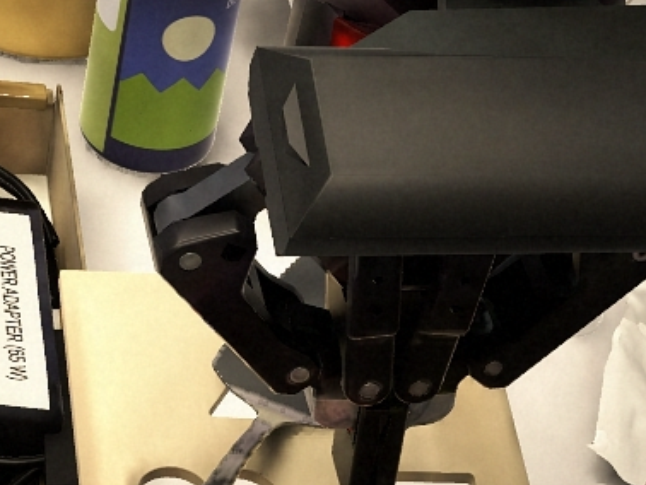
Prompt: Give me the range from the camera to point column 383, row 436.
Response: Approx. 752 mm

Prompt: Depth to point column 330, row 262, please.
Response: Approx. 712 mm

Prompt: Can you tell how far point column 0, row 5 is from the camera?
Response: Approx. 1142 mm

